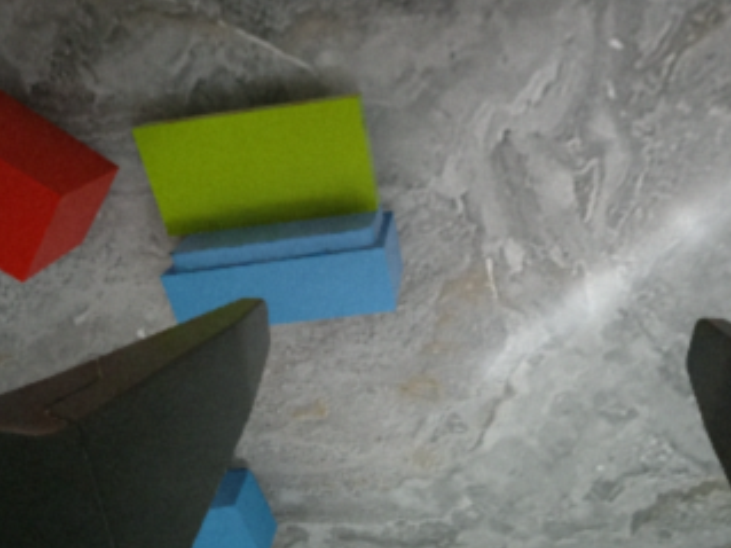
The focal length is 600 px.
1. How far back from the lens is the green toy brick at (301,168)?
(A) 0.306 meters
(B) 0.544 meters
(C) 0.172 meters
(C)
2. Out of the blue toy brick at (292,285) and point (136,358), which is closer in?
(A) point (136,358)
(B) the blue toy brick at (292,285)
(A)
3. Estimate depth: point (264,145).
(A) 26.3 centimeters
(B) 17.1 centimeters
(B)
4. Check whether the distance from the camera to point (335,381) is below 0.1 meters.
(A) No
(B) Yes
(A)
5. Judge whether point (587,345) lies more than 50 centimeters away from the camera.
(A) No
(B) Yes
(A)
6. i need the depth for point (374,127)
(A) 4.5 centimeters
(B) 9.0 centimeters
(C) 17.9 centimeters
(C)
